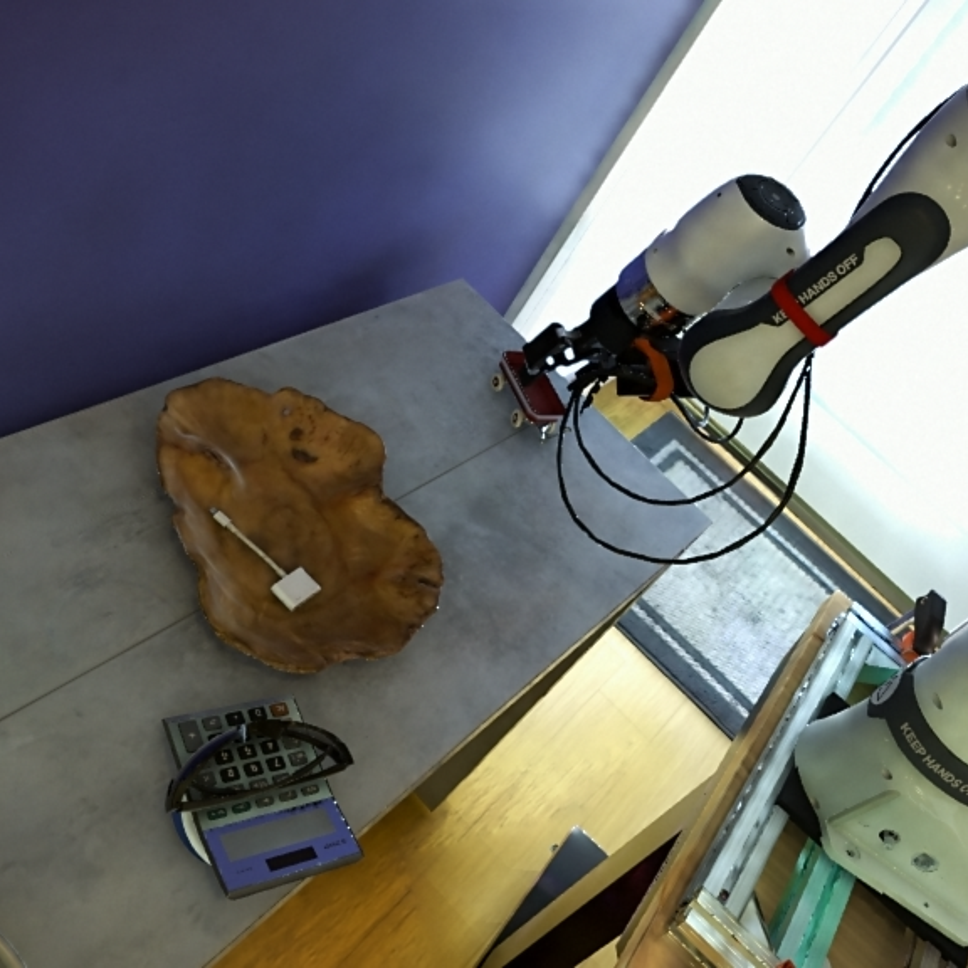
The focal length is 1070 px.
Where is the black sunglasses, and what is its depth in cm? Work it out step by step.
Location: (286, 728)
Endpoints: (173, 779), (337, 737)
Size in the image = √((337 - 173)² + (779 - 737)²) = 169 px
Real size ≈ 11.7 cm
Depth = focal length × real size / size in the image = 1070 × 11.7 / 169 = 74.1 cm
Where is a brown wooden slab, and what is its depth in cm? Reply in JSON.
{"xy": [214, 447], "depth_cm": 96.3}
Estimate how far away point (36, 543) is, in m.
0.858
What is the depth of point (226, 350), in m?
1.132
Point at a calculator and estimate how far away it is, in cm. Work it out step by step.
Location: (288, 852)
Endpoints: (208, 857), (344, 815)
Size in the image = √((344 - 208)² + (857 - 815)²) = 142 px
Real size ≈ 10.2 cm
Depth = focal length × real size / size in the image = 1070 × 10.2 / 142 = 76.9 cm
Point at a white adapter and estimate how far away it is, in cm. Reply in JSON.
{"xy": [294, 597], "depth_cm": 91.0}
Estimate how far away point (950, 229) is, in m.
0.800
